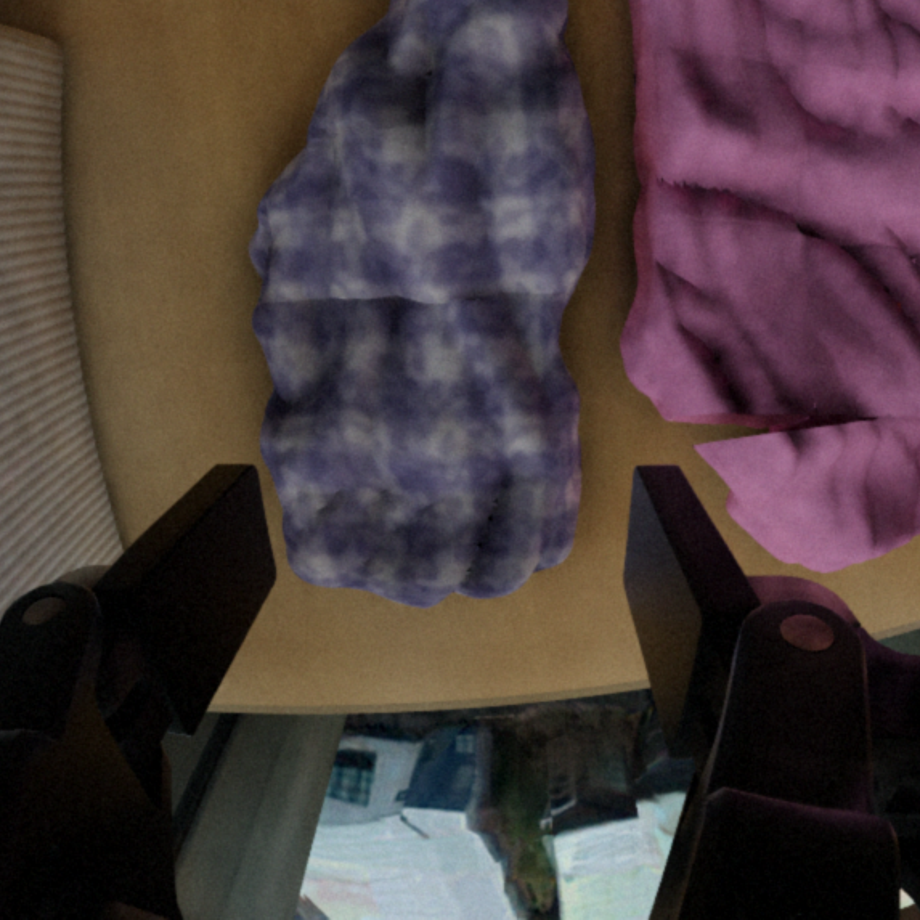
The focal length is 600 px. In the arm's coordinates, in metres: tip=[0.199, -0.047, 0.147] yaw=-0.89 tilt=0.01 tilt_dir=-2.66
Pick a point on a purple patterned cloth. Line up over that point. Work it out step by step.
Purple patterned cloth: at (456, 439)
Going straight down, the gripper lands at: (480, 350)
Offset right in the image ≈ -0.009 m
Offset up in the image ≈ -0.032 m
Image right, in the arm's axes = (cos(yaw), sin(yaw)) = (cos(-0.89), sin(-0.89)) = (0.629, -0.777)
Image up, in the arm's axes = (-sin(yaw), cos(yaw)) = (0.777, 0.629)
Move = offset right × image right + offset up × image up = -0.009 × (0.629, -0.777) + (-0.032) × (0.777, 0.629) = (-0.031, -0.013) m
Goal = tip + move = (0.199, -0.047) + (-0.031, -0.013) = (0.168, -0.060) m
Length of the move = √((-0.031)² + (-0.013)²) = 0.034 m
Lined up already (within 0.02 m)? 0.034 ≥ 0.02, so no
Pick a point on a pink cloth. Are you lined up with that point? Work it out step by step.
Pink cloth: at (880, 360)
Going straight down, the gripper lands at: (480, 350)
Offset right in the image ≈ 0.137 m
Offset up in the image ≈ 0.007 m
Image right, in the arm's axes = (cos(yaw), sin(yaw)) = (cos(-0.89), sin(-0.89)) = (0.629, -0.777)
Image up, in the arm's axes = (-sin(yaw), cos(yaw)) = (0.777, 0.629)
Move = offset right × image right + offset up × image up = 0.137 × (0.629, -0.777) + 0.007 × (0.777, 0.629) = (0.092, -0.102) m
Goal = tip + move = (0.199, -0.047) + (0.092, -0.102) = (0.291, -0.149) m
Length of the move = √(0.092² + (-0.102)²) = 0.137 m
Lined up (within 0.02 m)? 0.137 ≥ 0.02, so no
